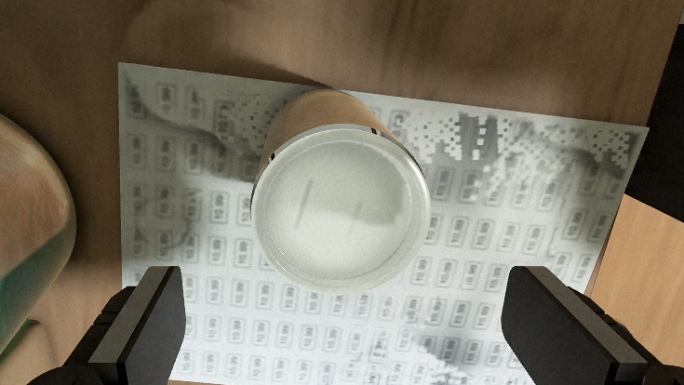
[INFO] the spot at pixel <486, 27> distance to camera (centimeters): 23.6
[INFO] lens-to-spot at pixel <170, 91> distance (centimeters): 22.7
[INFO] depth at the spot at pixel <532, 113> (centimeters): 25.4
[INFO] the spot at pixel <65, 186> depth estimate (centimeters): 23.4
